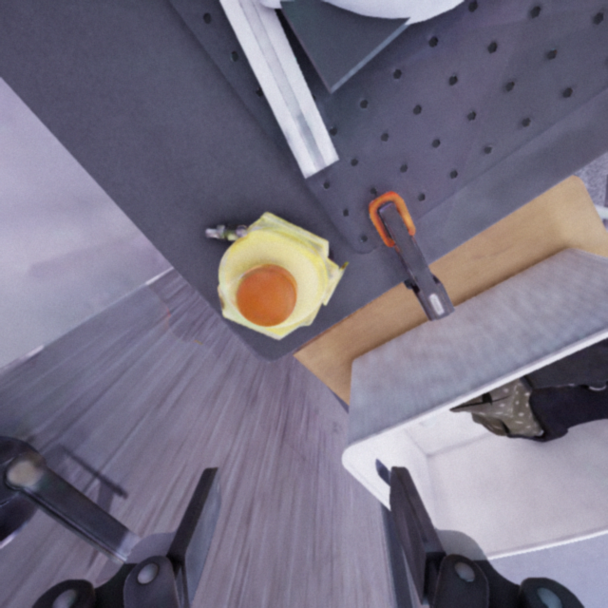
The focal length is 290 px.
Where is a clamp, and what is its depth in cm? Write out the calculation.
Pixel: (395, 220)
Opposite edges: (380, 195), (441, 318)
Apparent size = √((441 − 380)² + (318 − 195)²) = 137 px
True size ≈ 10.3 cm
Depth = focal length × true size ÷ apparent size = 290 × 10.3 ÷ 137 = 21.8 cm
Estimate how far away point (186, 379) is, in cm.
48.8
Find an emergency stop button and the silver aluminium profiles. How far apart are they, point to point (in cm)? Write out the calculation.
Emergency stop button: at (257, 274), depth ≈ 17.8 cm
Silver aluminium profiles: at (266, 55), depth ≈ 18.0 cm
Gap in the image plane ≈ 13.4 cm
Depth gap = 18.0 − 17.8 = 0.2 cm
Total distance = √(gap in the image plane² + depth gap²) = √(13.4² + 0.2²) = 13.4 cm
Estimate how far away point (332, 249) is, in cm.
25.6
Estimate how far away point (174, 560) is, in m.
0.09
